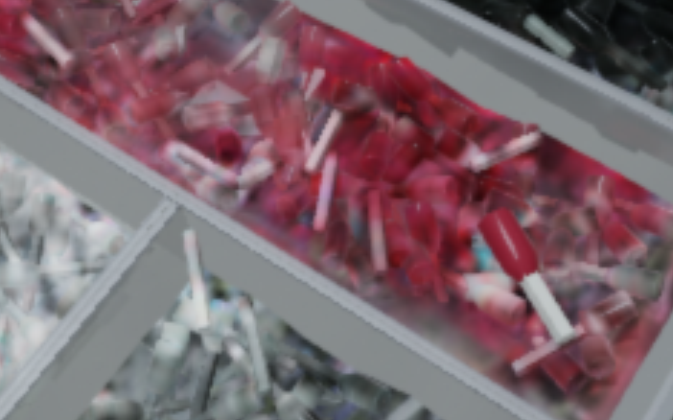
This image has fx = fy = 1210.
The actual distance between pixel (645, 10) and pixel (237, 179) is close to 0.055 m.
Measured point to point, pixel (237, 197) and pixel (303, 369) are 0.021 m apart.
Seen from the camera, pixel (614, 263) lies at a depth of 0.135 m.
